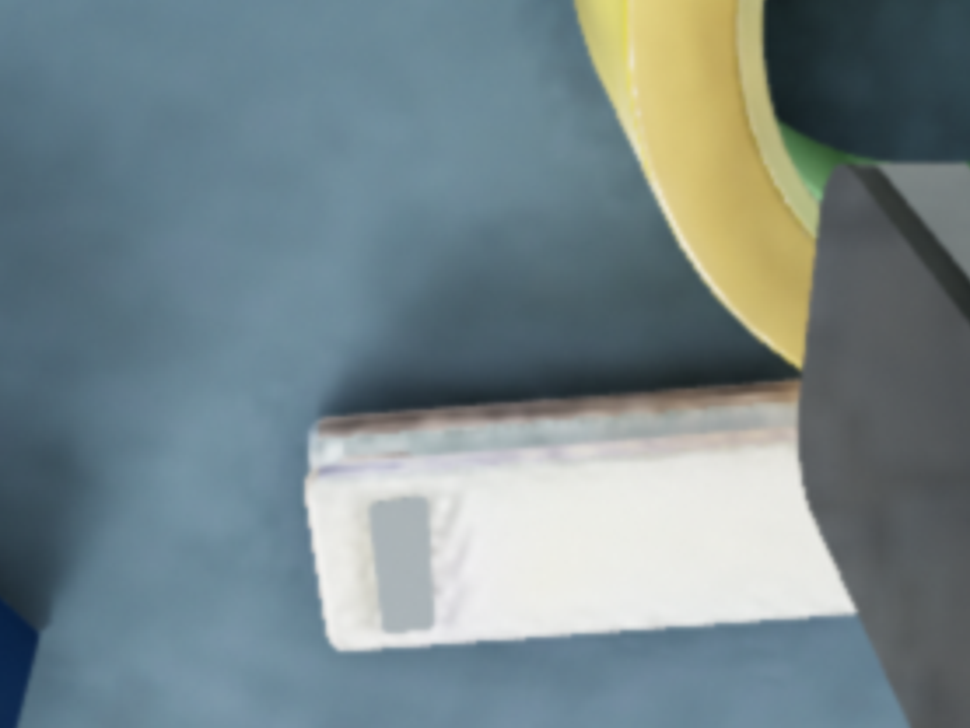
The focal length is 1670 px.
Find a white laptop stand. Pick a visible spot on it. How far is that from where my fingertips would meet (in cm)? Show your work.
Where the fingertips would meet: at (317, 332), depth ≈ 9.7 cm
White laptop stand: at (421, 526), depth ≈ 23.7 cm
Forward = object depth - fingertip depth = 23.7 - 9.7 = 14.0 cm
Right of the fingertips ≈ 1.1 cm
Down from the fingertips ≈ 4.1 cm
Distance = sqrt(forward^2 + right^2 + down^2) = sqrt(14.0^2 + 1.1^2 + 4.1^2) = 14.6 cm
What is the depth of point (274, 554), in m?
0.259
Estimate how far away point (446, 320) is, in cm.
24.4
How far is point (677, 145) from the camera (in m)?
0.183
